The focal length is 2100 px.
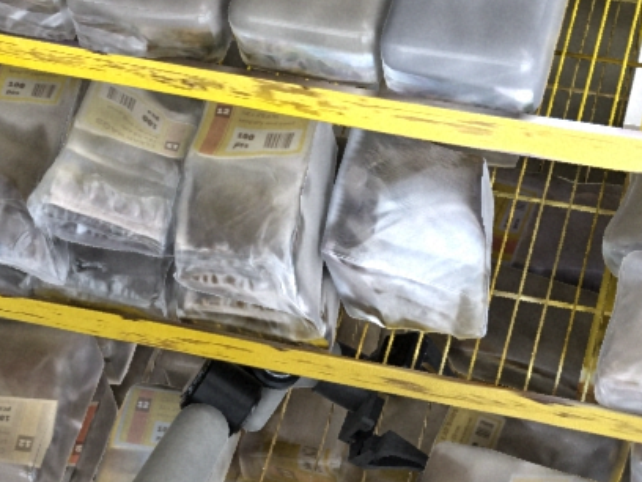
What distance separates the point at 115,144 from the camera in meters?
1.821

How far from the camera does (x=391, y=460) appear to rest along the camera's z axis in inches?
80.93

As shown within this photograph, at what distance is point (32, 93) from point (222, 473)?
1.500ft

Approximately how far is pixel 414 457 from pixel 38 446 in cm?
36.0

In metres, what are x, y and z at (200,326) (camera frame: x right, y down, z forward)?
(-0.107, 0.076, 1.868)

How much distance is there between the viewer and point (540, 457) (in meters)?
2.012

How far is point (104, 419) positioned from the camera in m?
2.131

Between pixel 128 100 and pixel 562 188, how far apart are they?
1.817ft

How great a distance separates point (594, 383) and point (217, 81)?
1.373 feet

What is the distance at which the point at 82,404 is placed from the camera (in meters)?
2.054

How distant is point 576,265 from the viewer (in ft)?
7.012

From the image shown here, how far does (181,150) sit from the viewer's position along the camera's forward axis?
1.830 metres

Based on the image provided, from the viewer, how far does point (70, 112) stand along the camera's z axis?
1873 millimetres

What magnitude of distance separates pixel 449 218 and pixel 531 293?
30.4 centimetres

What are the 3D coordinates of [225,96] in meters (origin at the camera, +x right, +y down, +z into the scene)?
(-0.079, -0.120, 1.752)

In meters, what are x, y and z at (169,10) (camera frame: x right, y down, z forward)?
(-0.122, -0.185, 1.689)

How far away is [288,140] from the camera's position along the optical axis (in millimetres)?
1806

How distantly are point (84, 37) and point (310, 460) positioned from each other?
0.632 meters
